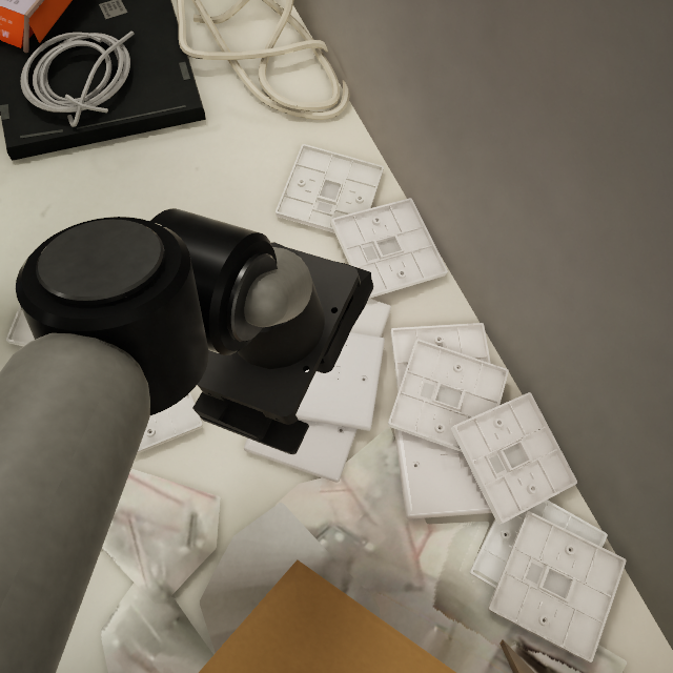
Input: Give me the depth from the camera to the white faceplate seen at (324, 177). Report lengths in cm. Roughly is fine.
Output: 79
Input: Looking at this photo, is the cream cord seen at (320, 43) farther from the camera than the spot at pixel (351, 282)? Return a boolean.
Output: true
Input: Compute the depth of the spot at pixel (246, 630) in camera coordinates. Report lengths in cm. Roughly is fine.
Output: 51
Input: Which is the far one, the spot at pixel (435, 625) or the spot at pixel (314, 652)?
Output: spot at pixel (435, 625)
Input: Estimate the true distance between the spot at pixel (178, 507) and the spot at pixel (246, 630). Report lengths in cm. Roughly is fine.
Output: 17
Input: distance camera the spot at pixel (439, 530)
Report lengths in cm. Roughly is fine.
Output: 66
